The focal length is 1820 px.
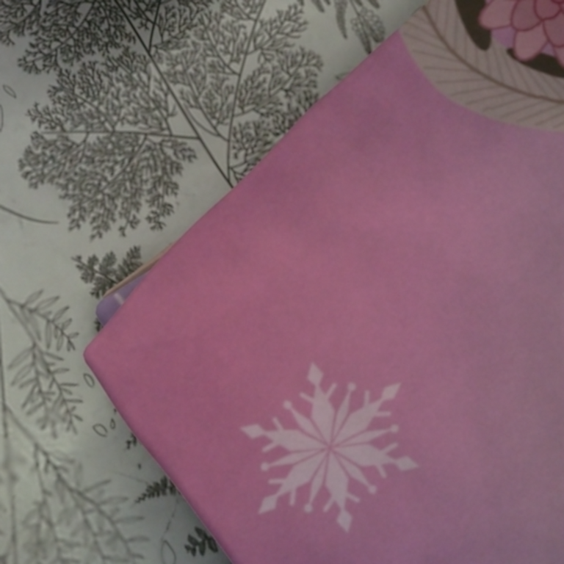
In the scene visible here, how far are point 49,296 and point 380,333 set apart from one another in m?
0.12

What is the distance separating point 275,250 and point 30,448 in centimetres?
11.1

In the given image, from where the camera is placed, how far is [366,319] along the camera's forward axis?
0.55m

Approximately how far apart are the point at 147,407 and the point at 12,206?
0.11 m

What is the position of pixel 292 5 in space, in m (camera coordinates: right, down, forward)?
(0.004, -0.094, 0.621)

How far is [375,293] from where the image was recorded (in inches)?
21.62

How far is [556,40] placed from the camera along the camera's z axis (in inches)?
22.29

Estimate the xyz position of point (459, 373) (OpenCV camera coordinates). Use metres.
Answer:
(0.053, 0.027, 0.549)

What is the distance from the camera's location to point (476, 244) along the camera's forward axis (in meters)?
0.55

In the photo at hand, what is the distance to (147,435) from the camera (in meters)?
0.54

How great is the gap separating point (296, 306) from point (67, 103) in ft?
0.41

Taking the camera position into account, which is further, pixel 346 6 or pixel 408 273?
pixel 346 6

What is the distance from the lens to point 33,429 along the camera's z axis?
0.59 m

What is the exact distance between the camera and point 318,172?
1.818ft

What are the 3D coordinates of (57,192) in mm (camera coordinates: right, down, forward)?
(-75, -30, 609)

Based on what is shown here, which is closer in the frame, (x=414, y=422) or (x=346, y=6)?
(x=414, y=422)

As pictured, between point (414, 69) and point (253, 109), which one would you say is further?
point (253, 109)

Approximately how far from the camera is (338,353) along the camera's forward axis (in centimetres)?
54.5

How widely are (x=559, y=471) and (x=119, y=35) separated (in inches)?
8.30

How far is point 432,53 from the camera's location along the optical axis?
564 millimetres

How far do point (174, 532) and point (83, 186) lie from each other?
0.391 ft
